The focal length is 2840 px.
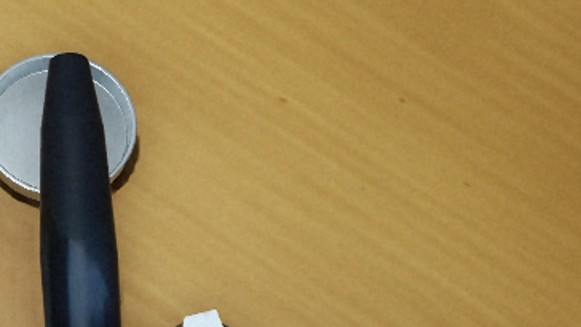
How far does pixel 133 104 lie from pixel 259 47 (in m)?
0.038

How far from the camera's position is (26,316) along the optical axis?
0.697 m

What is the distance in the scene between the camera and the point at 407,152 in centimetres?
73.3

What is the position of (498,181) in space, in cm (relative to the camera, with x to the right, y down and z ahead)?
(5.3, 0.5, 73.1)

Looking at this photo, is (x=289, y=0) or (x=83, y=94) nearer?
(x=83, y=94)

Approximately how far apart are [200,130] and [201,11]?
3.7cm

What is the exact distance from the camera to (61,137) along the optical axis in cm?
69.8

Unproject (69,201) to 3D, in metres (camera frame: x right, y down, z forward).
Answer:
(-0.054, 0.009, 0.689)

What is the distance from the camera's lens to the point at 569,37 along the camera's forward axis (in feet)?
2.483

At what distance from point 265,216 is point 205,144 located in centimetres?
2.6

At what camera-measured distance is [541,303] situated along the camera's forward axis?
713mm

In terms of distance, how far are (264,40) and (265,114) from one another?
23mm

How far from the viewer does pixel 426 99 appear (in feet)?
2.435

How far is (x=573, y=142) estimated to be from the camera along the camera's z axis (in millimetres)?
739

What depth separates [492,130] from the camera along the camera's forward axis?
29.10 inches

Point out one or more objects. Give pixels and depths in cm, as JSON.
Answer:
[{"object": "black soldering iron", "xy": [82, 168], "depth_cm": 69.4}]
